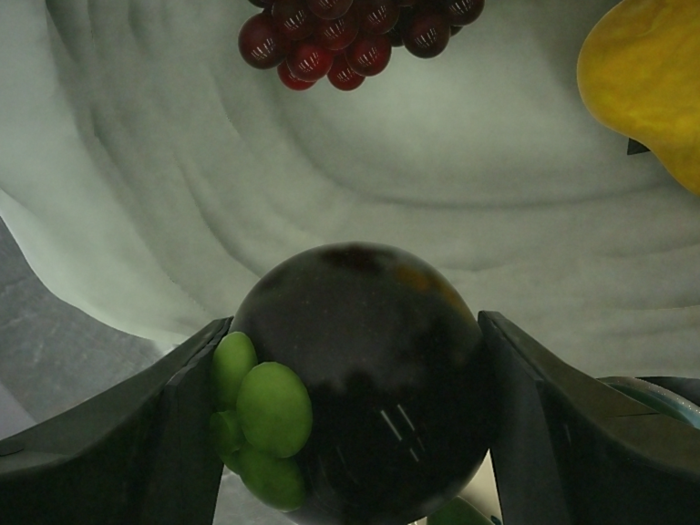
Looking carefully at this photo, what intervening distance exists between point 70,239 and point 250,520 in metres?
0.349

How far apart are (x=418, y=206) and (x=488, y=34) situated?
89 millimetres

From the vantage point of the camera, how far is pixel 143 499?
89 millimetres

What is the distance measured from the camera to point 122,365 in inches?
17.16

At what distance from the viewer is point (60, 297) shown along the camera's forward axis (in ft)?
0.680

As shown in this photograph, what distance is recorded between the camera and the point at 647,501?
0.068 m

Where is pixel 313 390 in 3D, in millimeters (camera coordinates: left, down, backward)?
(6, 23, -108)

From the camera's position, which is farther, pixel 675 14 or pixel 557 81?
pixel 557 81

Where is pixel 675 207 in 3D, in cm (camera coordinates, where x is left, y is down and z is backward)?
(-14.5, -2.5, -26.9)

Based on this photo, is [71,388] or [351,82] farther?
[71,388]

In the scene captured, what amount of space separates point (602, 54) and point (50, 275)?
215 millimetres

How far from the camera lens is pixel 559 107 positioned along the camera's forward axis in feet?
0.932

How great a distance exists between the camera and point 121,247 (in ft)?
0.672

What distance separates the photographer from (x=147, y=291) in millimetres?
208

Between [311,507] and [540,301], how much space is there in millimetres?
149

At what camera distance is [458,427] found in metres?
0.113

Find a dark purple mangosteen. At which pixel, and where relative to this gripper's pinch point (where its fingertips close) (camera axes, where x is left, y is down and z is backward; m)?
(323,414), offset (0.006, 0.015, 0.037)

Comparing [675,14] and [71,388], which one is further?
[71,388]
